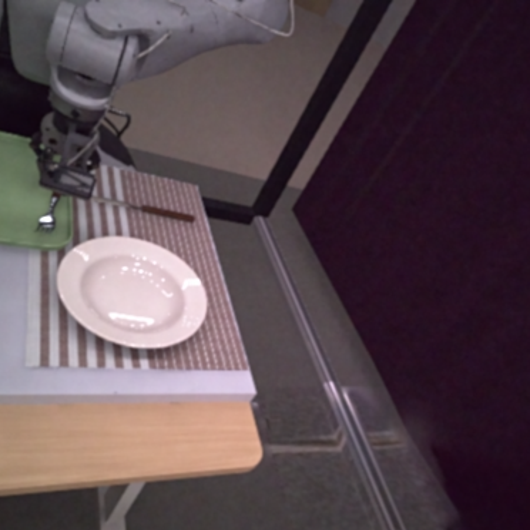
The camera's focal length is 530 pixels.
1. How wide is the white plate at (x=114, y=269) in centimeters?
21.3 cm
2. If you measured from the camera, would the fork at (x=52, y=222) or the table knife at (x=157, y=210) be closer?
the fork
